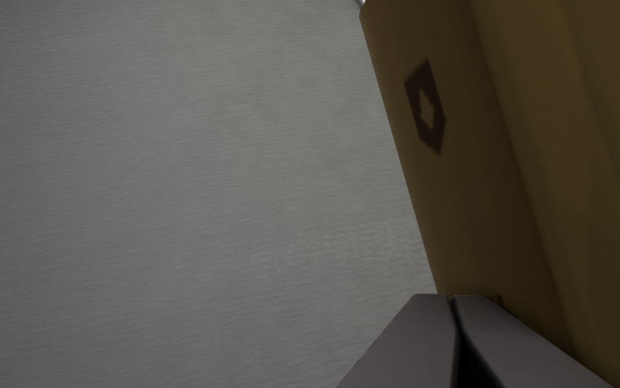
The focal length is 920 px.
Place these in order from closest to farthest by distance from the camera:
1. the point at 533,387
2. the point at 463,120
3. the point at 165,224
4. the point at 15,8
the point at 533,387, the point at 463,120, the point at 165,224, the point at 15,8

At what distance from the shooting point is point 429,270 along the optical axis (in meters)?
0.258

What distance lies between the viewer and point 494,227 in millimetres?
99

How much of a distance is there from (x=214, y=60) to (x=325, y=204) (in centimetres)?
7.3

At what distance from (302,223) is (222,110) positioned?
2.10 inches

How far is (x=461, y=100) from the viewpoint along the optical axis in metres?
0.100

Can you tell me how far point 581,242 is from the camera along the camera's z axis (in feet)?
0.303

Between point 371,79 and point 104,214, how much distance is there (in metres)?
0.103

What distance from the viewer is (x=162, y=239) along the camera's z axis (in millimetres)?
259

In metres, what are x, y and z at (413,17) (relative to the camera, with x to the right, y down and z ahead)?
(0.012, -0.021, 0.106)

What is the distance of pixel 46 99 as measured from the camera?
0.294 metres

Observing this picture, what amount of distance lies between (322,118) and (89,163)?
7.5cm

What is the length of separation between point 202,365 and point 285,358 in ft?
0.069

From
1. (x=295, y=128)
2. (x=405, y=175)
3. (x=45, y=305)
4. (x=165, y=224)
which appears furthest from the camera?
(x=295, y=128)

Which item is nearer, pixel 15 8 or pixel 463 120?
pixel 463 120

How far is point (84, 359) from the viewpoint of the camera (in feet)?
0.760

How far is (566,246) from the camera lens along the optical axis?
0.092 meters

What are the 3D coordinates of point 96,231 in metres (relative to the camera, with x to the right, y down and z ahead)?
(-0.060, 0.010, 0.259)

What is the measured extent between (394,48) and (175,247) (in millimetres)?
155

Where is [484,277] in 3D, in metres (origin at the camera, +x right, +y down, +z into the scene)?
(0.020, 0.009, 0.103)

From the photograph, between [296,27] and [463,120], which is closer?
[463,120]

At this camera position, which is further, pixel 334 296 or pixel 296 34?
pixel 296 34

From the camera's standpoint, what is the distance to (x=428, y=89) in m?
0.107
